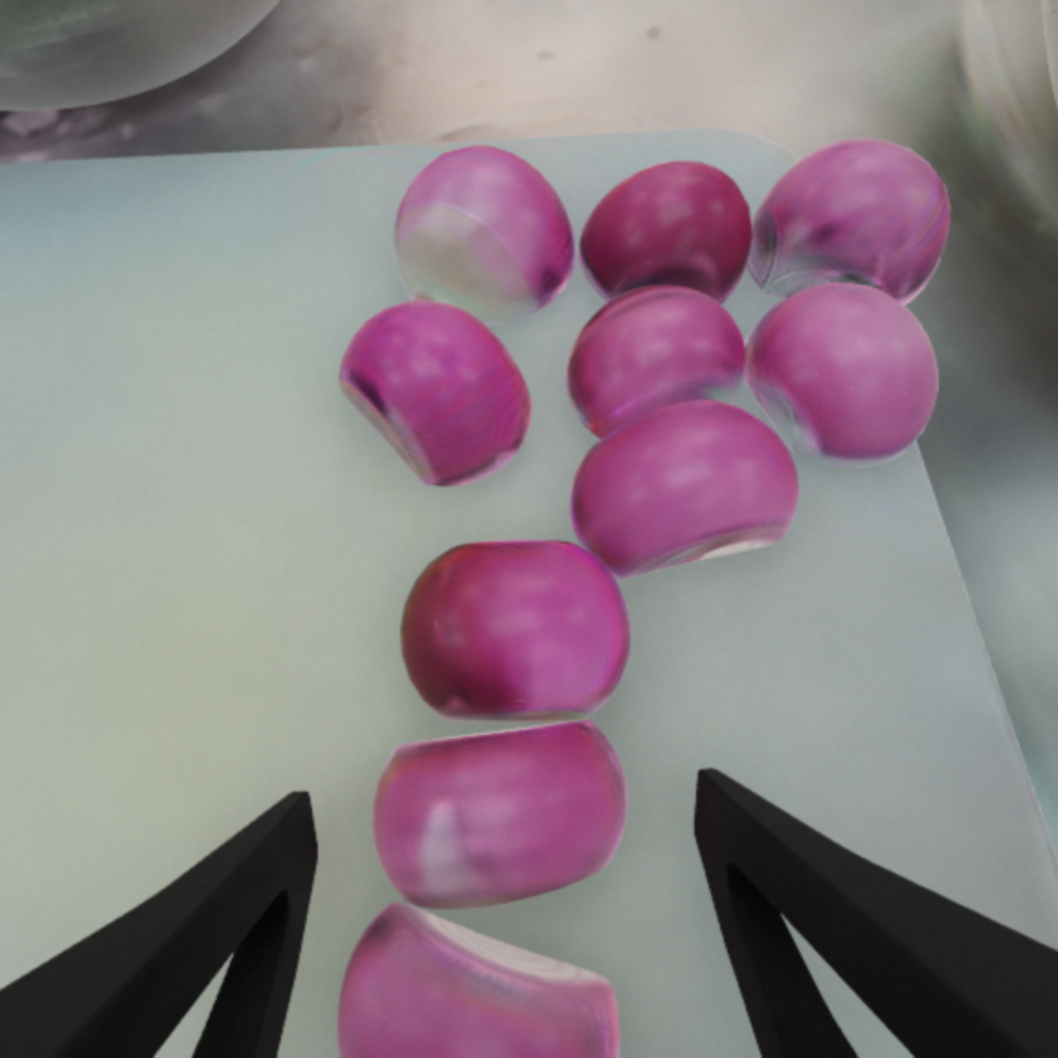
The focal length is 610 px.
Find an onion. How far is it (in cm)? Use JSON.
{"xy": [483, 810], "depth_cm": 10.2}
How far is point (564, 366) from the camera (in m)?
0.159
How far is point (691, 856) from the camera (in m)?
0.124
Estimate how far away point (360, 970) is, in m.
0.107
